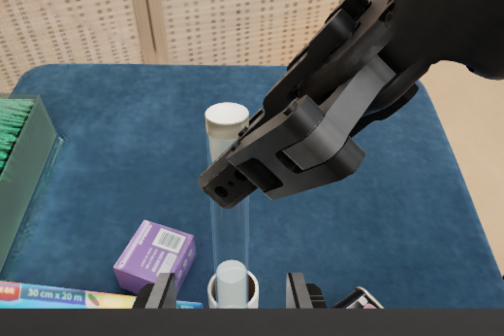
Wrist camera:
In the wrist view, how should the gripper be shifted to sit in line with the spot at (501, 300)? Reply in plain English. Needs 302 mm right and 165 mm down to point at the spot at (501, 300).
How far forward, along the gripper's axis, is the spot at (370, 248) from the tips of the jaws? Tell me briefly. Approximately 342 mm.
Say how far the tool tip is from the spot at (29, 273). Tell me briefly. Looks like 425 mm.
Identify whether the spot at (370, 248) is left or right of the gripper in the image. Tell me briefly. Hmm, right.
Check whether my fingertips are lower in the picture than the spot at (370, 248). Yes.
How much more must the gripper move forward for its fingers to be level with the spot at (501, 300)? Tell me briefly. Close to 285 mm.
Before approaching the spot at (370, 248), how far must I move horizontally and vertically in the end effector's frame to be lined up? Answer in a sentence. The in-plane displacement from the gripper axis to the spot at (370, 248) amounts to 165 mm right and 126 mm down.
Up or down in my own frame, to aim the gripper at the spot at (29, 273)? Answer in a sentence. In the gripper's own frame, pointing straight at the spot at (29, 273) requires the gripper to move down.
